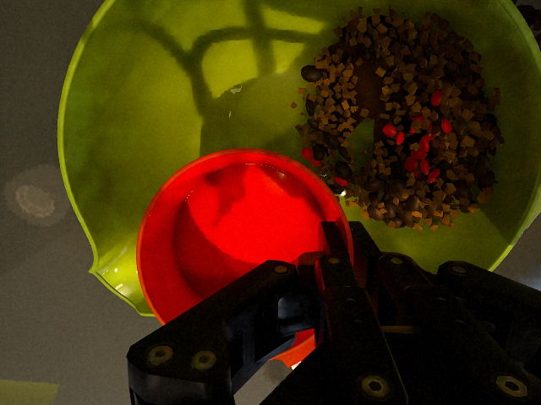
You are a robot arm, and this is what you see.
Report the depth value at point x=434, y=30.
A: 4.3 centimeters
B: 15.3 centimeters
C: 8.1 centimeters
-> B
At what distance from the camera does point x=243, y=154 appear?
A: 15.3 centimeters
B: 50.2 centimeters
C: 27.7 centimeters
D: 8.4 centimeters
-> A
What distance is point x=321, y=336 from the camera at?
A: 7.0 centimeters
B: 4.8 centimeters
C: 10.4 centimeters
-> C
distance point x=412, y=283 and point x=168, y=83
A: 15.1 centimeters
B: 29.2 centimeters
-> A
At what distance from the camera does point x=412, y=283 appear?
A: 10.9 centimeters
B: 6.1 centimeters
-> A
Compute the depth of point x=260, y=199 in camera coordinates.
A: 19.1 centimeters
B: 110.3 centimeters
C: 34.2 centimeters
D: 61.4 centimeters
-> A
